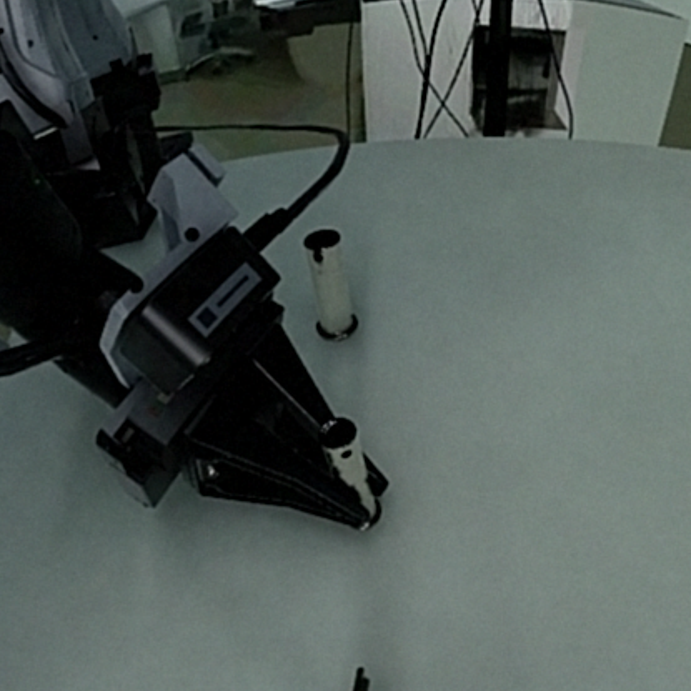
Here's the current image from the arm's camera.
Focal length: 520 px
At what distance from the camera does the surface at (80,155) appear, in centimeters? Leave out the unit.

23.5

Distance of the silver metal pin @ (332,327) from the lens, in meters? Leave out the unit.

0.310

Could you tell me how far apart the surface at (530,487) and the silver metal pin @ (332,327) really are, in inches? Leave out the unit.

5.8

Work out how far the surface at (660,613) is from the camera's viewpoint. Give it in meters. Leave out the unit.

0.171

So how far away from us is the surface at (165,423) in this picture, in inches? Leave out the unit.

7.2

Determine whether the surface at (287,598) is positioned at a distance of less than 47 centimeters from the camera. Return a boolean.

True

